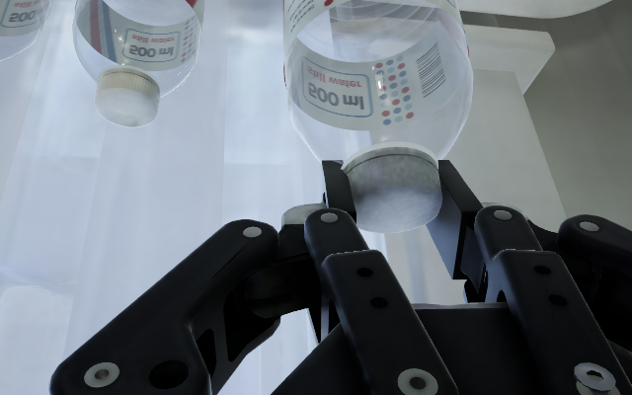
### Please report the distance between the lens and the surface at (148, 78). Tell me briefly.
About 249 millimetres from the camera.

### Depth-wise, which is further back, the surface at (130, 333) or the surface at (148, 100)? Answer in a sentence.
The surface at (148, 100), it's more distant.

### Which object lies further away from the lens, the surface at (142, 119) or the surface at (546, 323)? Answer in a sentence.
The surface at (142, 119) is more distant.

